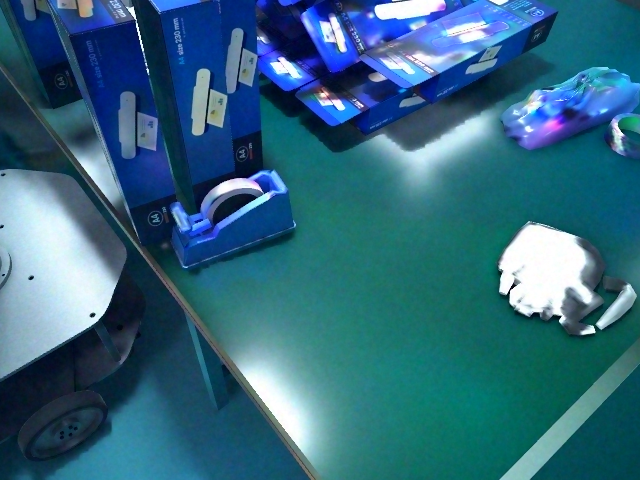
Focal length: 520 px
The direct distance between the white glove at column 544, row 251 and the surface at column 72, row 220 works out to 104.1 cm.
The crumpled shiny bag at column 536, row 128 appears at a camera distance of 100.1 cm.
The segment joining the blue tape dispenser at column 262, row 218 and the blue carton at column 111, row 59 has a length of 31.3 cm.
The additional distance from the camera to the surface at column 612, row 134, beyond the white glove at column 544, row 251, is 18.5 cm.
